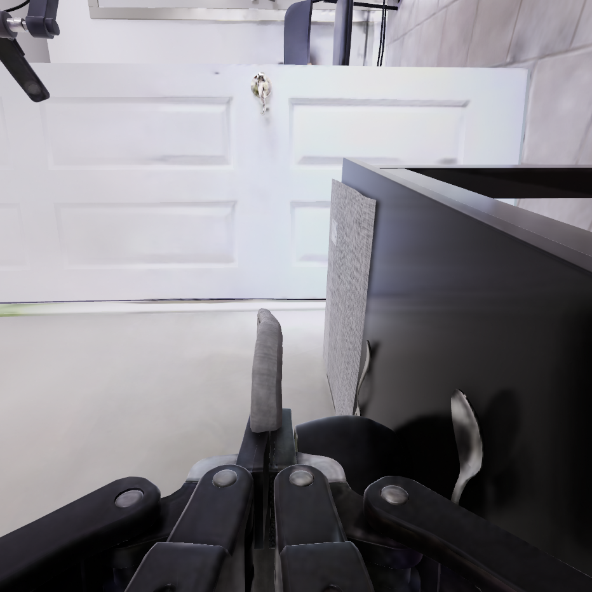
In the real scene, the small grey quilted mat at <267, 331> and the surface at <361, 379> are separated by 38.7 cm, point to point.
Given the small grey quilted mat at <267, 331> and the large grey woven placemat at <348, 342>, the farther one from the lens is the large grey woven placemat.
By my estimate, the surface at <340, 205> is 63.6 cm from the camera.
The silver spoon at <472, 464> appears at a camera distance of 21.7 cm.
The surface at <531, 487> lies at roughly 17.3 cm from the camera.
